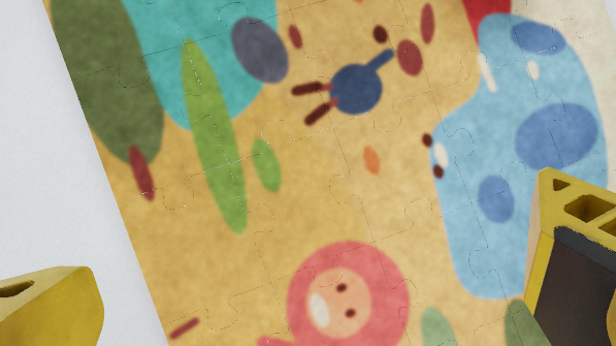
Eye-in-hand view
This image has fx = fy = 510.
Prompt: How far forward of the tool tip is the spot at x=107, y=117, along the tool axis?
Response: The spot at x=107, y=117: 0.109 meters.

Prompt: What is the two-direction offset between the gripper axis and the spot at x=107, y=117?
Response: The gripper should go 0.095 meters left and 0.021 meters down.

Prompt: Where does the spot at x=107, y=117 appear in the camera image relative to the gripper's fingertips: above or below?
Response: In the camera image, the spot at x=107, y=117 is above the gripper's fingertips.

